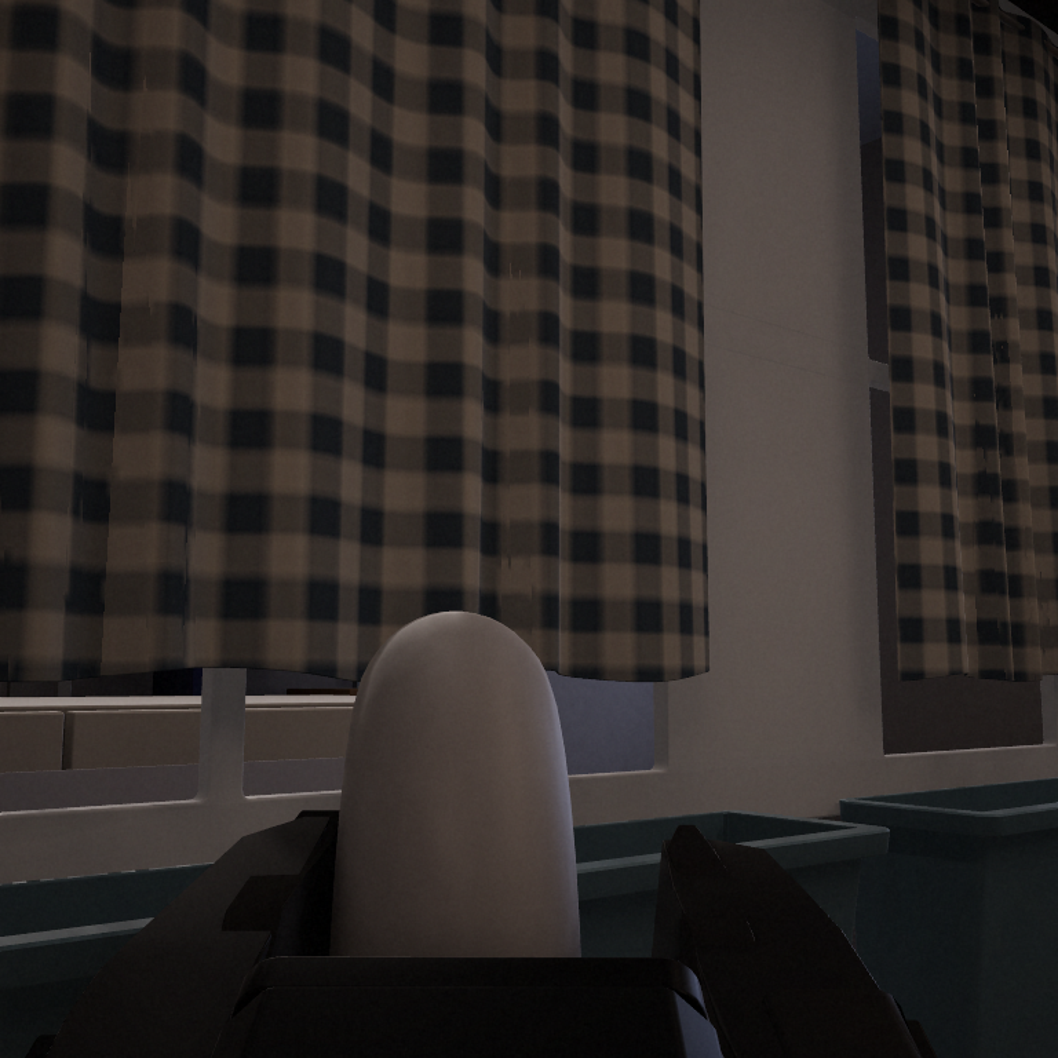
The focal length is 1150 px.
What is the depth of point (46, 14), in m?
0.22
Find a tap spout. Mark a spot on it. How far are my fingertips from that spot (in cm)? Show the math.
Where the fingertips would meet: at (499, 900), depth ≈ 13.8 cm
Tap spout: at (447, 688), depth ≈ 13.1 cm
Forward = object depth - fingertip depth = 13.1 - 13.8 = -0.7 cm
Right of the fingertips ≈ -0.6 cm
Down from the fingertips ≈ -2.6 cm
Distance = sqrt(forward^2 + right^2 + down^2) = sqrt((-0.7)^2 + (-0.6)^2 + (-2.6)^2) = 2.8 cm
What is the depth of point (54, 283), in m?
0.21
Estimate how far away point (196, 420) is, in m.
0.23
